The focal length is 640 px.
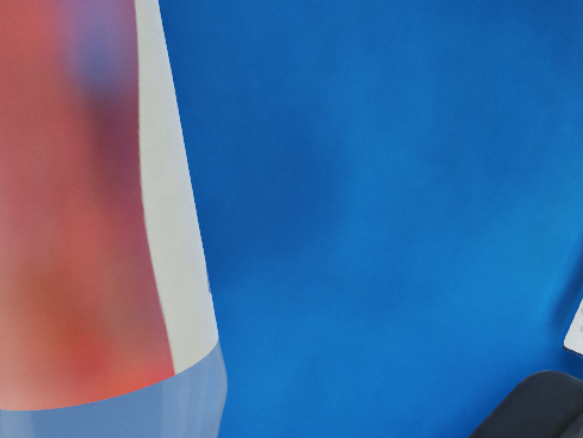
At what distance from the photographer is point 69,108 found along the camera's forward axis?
0.140 m

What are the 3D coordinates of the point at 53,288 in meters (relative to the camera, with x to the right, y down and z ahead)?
(-0.052, 0.015, 0.143)

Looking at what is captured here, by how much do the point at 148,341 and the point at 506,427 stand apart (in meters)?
0.162

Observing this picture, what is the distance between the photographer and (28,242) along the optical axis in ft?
0.463

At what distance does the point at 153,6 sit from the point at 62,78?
0.033 meters

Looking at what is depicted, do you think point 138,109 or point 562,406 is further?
point 562,406

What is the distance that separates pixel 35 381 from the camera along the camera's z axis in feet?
0.478

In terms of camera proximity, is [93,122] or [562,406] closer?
[93,122]

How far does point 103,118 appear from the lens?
0.144 meters

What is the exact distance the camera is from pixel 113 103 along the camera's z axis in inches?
5.72

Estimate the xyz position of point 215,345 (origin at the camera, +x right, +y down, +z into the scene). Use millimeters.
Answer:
(-21, 35, 173)

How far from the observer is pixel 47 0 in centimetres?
13.7

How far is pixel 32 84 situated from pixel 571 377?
226 millimetres

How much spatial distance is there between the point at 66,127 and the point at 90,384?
5.7 centimetres

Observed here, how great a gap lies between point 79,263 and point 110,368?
2.5 cm

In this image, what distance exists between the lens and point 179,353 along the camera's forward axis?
0.517ft

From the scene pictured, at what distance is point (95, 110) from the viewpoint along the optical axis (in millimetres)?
143

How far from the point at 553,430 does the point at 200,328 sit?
0.482 ft

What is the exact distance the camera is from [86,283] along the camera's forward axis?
144mm

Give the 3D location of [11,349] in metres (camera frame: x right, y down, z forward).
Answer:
(-0.062, 0.029, 0.145)
